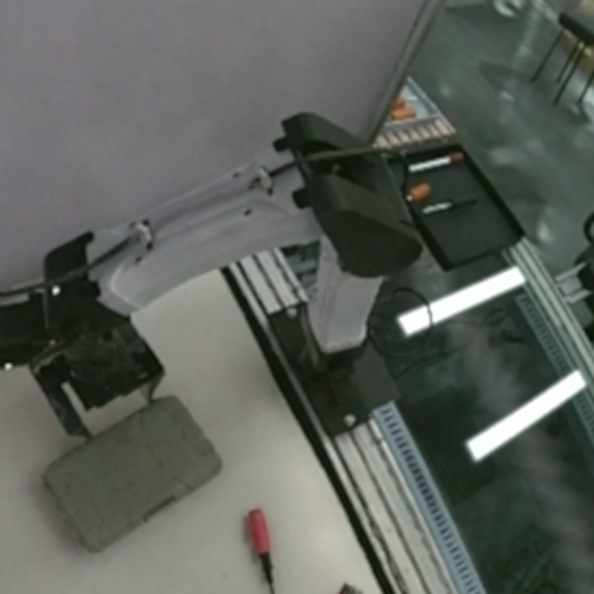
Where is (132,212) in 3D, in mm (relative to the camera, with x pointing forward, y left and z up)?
(788, 234, 127)

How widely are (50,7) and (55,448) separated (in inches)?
20.31

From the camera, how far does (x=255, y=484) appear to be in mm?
692

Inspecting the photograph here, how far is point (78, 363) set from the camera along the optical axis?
0.522 metres

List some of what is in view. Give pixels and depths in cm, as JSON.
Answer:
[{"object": "grey tool container", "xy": [156, 446], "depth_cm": 63.3}, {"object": "black tool tray", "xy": [454, 227], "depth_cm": 100.4}]

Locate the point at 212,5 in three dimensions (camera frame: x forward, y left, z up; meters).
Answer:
(0.550, 0.077, 0.318)

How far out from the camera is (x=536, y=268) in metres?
1.043

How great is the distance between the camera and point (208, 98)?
674mm

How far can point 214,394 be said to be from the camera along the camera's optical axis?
2.416ft

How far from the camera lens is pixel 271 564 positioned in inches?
24.99

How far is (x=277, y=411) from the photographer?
75.0 cm

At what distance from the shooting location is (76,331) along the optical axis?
1.366 ft

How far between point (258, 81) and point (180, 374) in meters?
0.404
